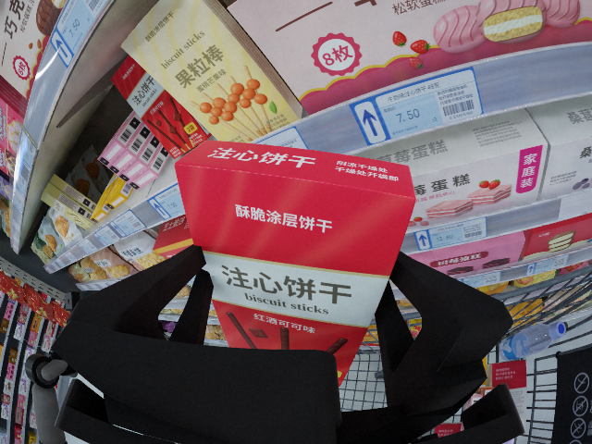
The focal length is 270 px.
Which one is more distant from the lens: the gray wire shopping cart at (570, 365) or pixel (222, 326)? Reply in plain English.
Answer:
The gray wire shopping cart at (570, 365), by depth.
From this vantage point, how far off is pixel (266, 416)? Reply in plain English.
Answer:
The camera is 39 mm from pixel (266, 416).
Camera distance of the red snack box at (304, 209)? Reply in plain English.
Answer:
Close to 85 mm.
